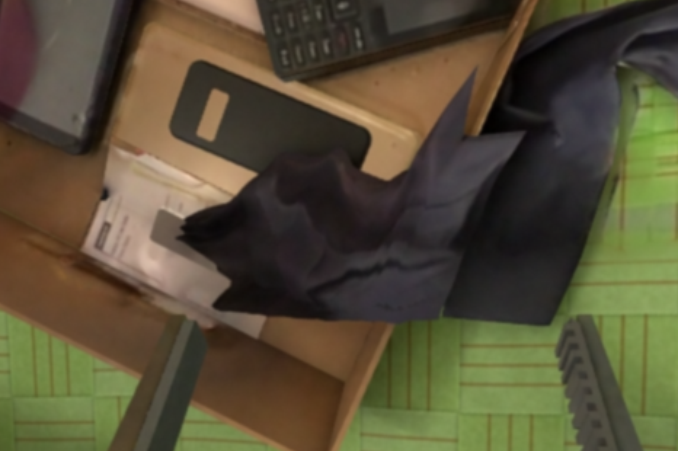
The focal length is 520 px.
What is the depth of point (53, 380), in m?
0.335
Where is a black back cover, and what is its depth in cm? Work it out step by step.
Location: (249, 133)
Opposite edges: (252, 171), (285, 94)
Apparent size = √((285 - 252)² + (171 - 94)²) = 84 px
Actual size ≈ 4.6 cm
Distance from the camera = focal length × actual size / apparent size = 520 × 4.6 / 84 = 28.5 cm
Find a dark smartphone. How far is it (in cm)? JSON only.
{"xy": [42, 15], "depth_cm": 29.5}
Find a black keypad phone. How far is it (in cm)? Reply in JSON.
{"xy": [348, 0], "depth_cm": 27.2}
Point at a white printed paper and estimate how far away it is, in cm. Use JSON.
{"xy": [133, 179], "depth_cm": 30.6}
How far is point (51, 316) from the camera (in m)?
0.272
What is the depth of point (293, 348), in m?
0.312
